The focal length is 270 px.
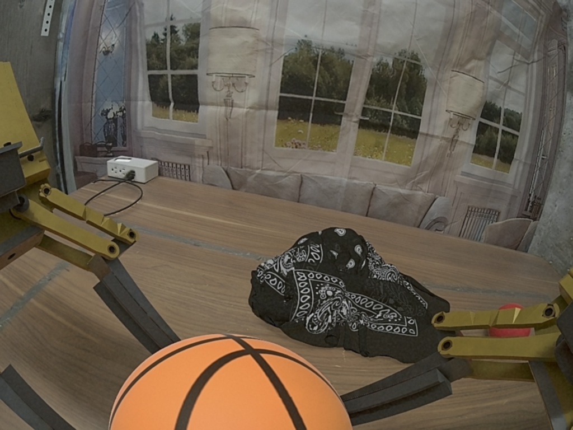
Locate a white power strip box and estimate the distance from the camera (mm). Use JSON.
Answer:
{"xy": [150, 170], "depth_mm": 657}

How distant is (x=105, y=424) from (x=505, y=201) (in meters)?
1.009

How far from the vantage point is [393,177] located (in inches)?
25.42

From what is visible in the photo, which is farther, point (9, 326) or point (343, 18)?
point (343, 18)

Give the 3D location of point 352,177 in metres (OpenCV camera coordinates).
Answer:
(0.165, -0.094, 0.656)

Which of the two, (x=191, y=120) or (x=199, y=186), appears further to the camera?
(x=199, y=186)

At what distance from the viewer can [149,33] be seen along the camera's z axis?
499mm

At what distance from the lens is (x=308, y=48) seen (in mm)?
491

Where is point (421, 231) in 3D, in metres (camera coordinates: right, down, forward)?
(0.366, 0.045, 0.671)

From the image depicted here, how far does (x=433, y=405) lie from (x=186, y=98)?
0.742 metres

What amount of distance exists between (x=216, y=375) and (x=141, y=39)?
2.490 ft

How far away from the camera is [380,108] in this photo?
573 millimetres

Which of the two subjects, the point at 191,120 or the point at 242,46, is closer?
the point at 242,46

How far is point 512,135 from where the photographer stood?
57.2 cm

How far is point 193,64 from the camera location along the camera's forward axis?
1.724 ft

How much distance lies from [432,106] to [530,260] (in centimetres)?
60.5

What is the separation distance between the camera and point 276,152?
2.071 feet

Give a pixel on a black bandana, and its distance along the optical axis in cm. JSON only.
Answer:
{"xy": [395, 309], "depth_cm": 34.2}

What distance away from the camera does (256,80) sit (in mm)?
537
